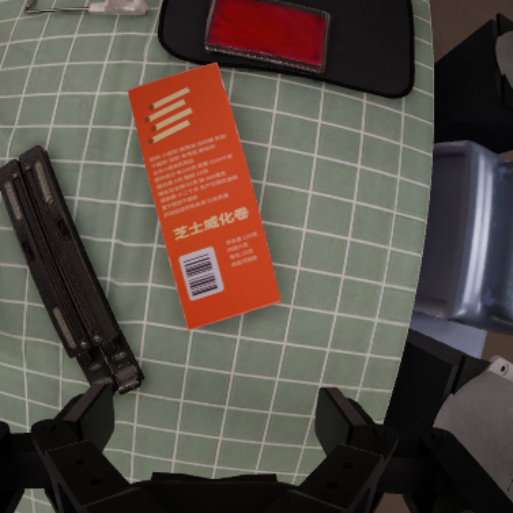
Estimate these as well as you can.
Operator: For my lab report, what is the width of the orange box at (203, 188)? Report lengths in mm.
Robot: Something like 81 millimeters.
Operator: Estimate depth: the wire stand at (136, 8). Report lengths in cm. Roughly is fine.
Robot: I'd say 29 centimeters.
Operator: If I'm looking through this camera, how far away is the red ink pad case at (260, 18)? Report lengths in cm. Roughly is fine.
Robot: About 29 centimeters.
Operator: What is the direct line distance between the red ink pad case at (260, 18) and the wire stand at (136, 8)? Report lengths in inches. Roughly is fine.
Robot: Roughly 5 inches.
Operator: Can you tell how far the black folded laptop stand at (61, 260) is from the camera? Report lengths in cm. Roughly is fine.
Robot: Around 33 centimeters.
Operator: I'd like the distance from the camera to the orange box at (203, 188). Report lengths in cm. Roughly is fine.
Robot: It's 29 centimeters away.
